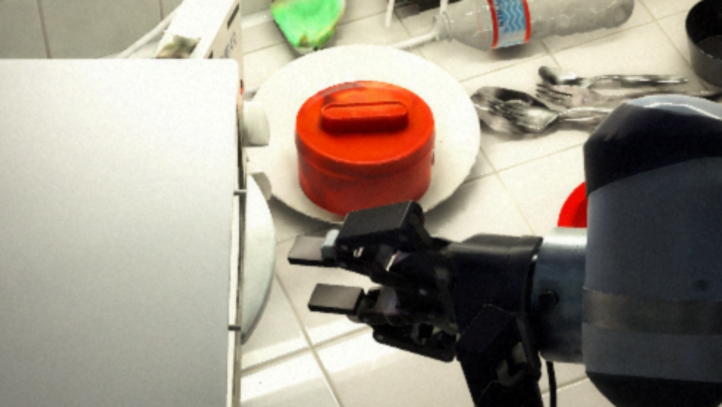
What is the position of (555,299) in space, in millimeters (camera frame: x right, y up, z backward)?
(122, -60, -1091)

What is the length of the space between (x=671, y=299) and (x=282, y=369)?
0.512 metres

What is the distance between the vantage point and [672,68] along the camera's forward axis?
5.373 feet

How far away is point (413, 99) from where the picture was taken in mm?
1518

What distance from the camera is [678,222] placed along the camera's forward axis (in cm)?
96.9

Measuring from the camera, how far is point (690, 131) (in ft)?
3.152

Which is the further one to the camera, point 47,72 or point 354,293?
point 47,72

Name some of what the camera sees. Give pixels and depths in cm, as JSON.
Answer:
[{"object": "red lidded container", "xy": [342, 147], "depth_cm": 146.8}, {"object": "green wedge", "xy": [311, 31], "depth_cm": 162.8}, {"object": "fork", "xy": [537, 115], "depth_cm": 158.5}]

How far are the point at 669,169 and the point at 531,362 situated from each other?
187 mm

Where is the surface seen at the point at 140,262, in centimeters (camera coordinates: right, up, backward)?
(-15.7, -4.2, -123.0)

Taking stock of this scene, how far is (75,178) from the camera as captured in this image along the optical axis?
50.34 inches

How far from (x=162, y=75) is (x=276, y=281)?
226mm

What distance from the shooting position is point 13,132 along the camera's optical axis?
1306mm

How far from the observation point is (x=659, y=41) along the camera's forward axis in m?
1.659

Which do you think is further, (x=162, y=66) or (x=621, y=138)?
(x=162, y=66)

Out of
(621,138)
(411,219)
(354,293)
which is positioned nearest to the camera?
(621,138)

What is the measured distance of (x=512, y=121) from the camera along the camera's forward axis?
156.8cm

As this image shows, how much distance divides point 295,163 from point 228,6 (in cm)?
16.6
